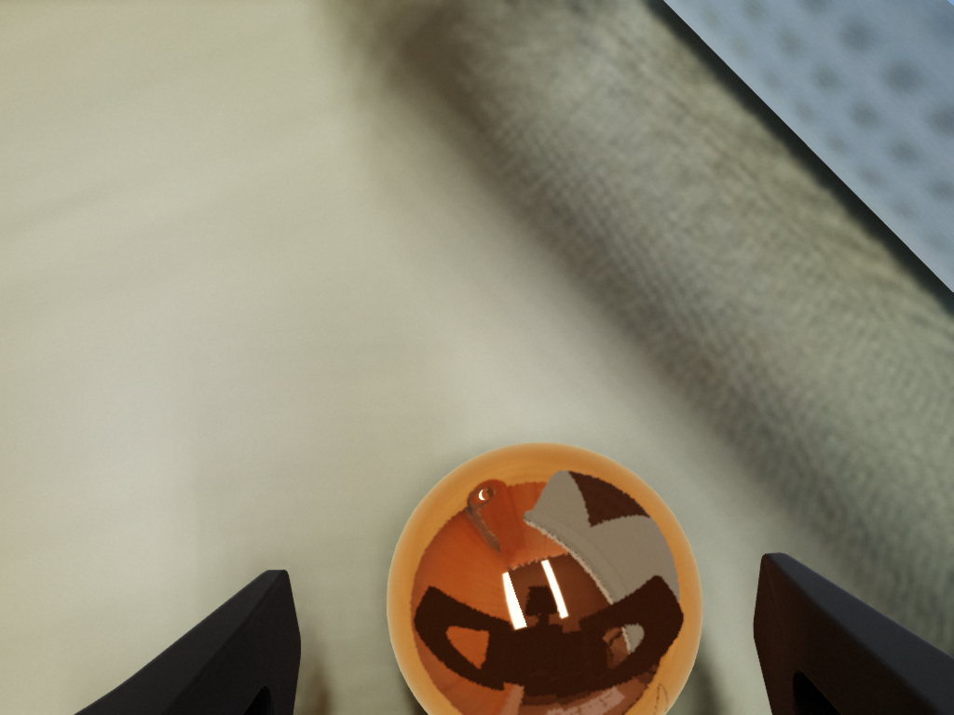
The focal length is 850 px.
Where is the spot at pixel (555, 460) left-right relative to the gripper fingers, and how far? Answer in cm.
right: 0.5

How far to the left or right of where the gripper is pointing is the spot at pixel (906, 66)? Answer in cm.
right: 4.6

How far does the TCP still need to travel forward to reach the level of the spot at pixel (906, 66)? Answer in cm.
2.2

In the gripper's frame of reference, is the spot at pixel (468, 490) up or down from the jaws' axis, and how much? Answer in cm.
up: 1.1

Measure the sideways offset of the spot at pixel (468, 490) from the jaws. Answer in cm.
left: 0.8

